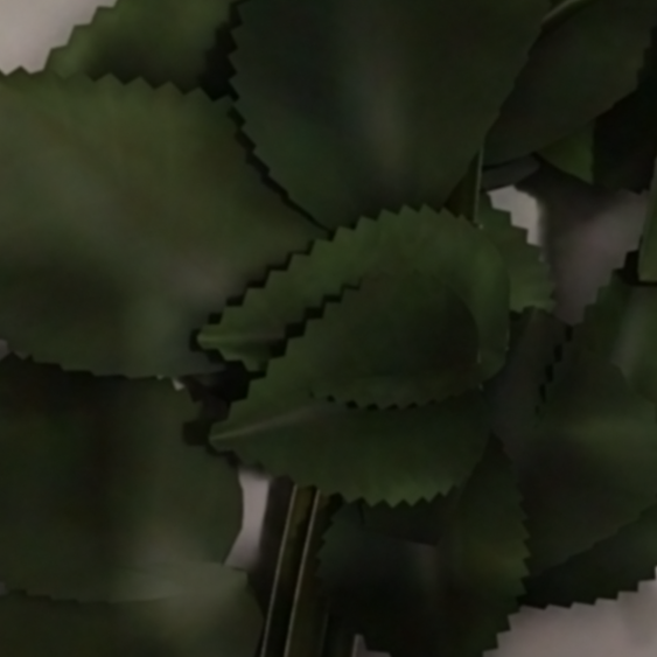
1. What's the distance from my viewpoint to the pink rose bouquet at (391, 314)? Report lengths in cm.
The pink rose bouquet at (391, 314) sits about 18.4 centimeters away.
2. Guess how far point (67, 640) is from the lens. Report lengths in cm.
The depth is 20.9 centimeters.
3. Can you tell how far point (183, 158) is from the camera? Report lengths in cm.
The depth is 20.1 centimeters.
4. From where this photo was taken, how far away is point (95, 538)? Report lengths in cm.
Close to 21.0 centimeters.
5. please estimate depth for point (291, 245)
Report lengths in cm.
Approximately 20.2 centimeters.
